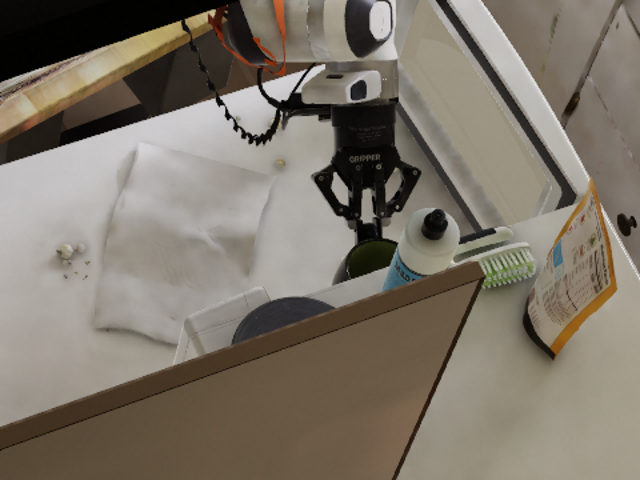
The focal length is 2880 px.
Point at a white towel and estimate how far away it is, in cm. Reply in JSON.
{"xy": [212, 206], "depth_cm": 364.0}
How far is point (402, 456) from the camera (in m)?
2.69
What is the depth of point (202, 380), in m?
2.27
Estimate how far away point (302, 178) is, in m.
3.69
